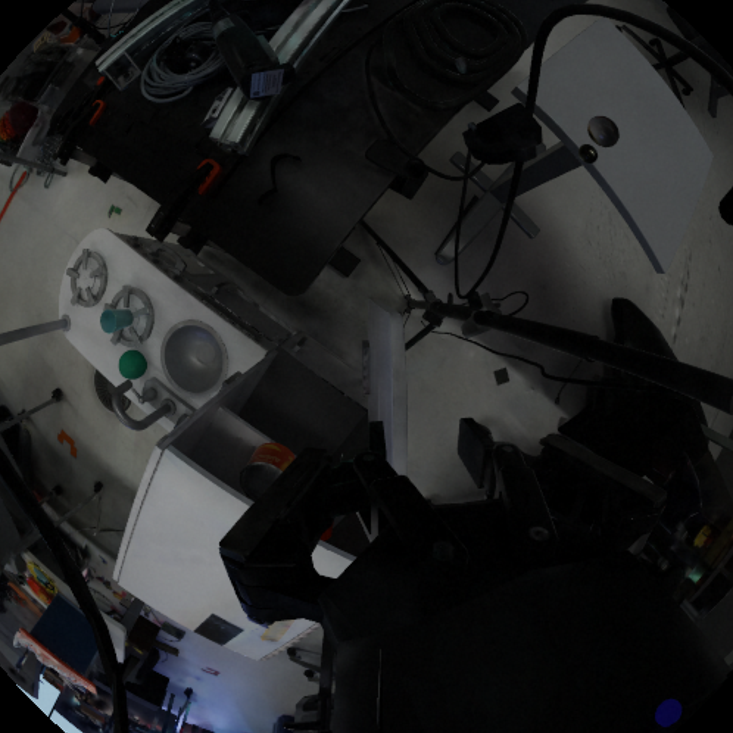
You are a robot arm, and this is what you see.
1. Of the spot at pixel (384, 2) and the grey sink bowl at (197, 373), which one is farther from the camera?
grey sink bowl at (197, 373)
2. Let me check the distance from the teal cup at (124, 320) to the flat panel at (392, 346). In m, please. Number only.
0.610
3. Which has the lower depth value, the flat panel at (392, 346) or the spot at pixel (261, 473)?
flat panel at (392, 346)
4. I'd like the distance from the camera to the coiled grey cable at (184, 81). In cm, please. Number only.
23.9
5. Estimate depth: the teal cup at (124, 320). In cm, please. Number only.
53.2
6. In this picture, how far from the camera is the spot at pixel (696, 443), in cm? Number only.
75.8
